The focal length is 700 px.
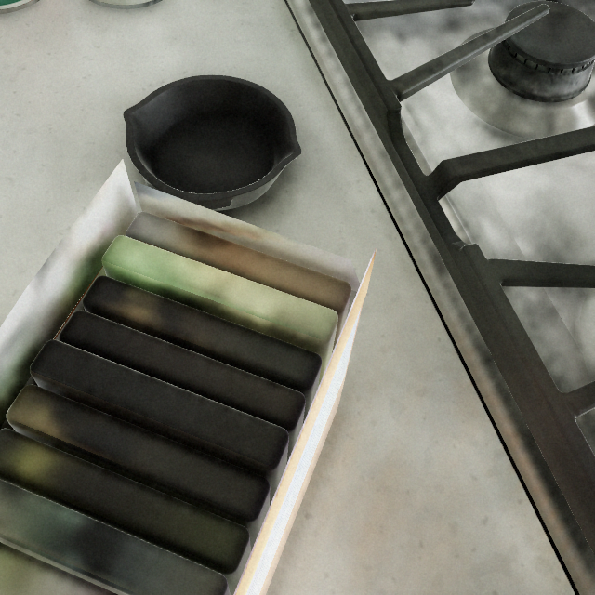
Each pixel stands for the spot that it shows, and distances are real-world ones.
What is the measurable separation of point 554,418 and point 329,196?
0.176 metres

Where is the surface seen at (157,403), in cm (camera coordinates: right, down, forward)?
(-4.1, 3.1, 20.2)

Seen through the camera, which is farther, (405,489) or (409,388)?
(409,388)

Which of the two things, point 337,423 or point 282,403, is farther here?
point 337,423

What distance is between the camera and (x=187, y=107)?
0.413 m

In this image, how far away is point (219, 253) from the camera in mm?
236

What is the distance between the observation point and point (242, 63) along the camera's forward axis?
1.475 ft

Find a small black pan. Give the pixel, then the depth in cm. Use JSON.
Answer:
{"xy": [235, 152], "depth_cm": 40.5}

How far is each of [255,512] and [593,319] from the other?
0.889ft

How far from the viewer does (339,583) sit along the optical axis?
0.287 m

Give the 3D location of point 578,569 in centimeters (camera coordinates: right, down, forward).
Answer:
(11.7, 11.3, 28.9)

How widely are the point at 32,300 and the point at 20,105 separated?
0.262 metres

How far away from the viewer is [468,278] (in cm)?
32.7

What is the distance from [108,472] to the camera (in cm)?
19.7

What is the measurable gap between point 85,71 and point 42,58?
3.1 cm

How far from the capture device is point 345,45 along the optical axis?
16.09 inches

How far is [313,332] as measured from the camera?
21.7 centimetres

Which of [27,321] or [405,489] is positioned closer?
[27,321]
